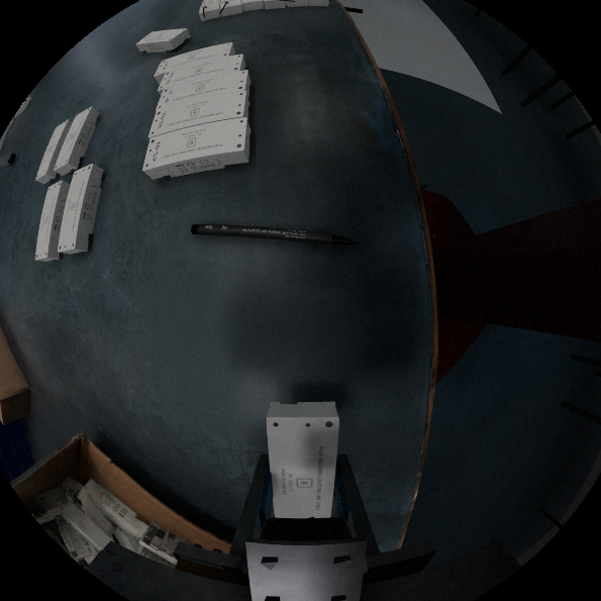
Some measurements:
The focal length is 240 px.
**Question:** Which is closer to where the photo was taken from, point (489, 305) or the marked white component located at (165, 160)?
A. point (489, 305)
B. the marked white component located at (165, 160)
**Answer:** B

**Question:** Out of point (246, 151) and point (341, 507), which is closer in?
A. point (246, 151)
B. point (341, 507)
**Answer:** B

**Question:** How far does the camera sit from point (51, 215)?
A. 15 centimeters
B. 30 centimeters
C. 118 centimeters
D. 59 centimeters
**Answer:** A

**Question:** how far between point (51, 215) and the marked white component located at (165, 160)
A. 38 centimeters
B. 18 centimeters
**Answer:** B

